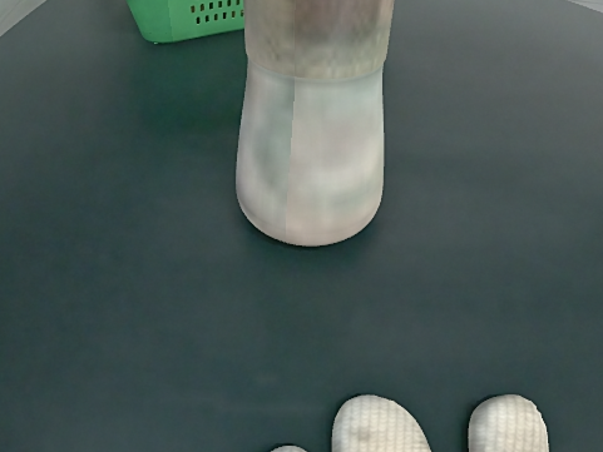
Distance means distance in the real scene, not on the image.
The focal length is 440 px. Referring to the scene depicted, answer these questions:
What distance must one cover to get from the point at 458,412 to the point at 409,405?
19 mm

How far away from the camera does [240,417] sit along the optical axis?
13.9 centimetres

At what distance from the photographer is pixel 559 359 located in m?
0.154

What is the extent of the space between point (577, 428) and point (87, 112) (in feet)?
1.058

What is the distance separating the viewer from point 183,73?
0.967 feet

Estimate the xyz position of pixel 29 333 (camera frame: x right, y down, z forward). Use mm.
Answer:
(-114, 44, 156)

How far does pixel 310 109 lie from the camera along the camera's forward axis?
140mm

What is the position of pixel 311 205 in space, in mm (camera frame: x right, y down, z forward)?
(4, -8, 165)

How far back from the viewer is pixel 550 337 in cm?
16.1

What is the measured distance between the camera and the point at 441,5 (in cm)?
41.6

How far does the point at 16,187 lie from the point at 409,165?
0.221 meters

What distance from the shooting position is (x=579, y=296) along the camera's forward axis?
17.5cm

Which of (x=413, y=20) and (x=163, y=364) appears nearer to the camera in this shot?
(x=163, y=364)

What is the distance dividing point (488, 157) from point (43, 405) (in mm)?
254

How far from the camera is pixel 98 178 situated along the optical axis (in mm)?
219

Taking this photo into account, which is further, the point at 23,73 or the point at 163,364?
the point at 23,73

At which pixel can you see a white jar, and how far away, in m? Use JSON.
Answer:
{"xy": [339, 158], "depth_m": 0.153}
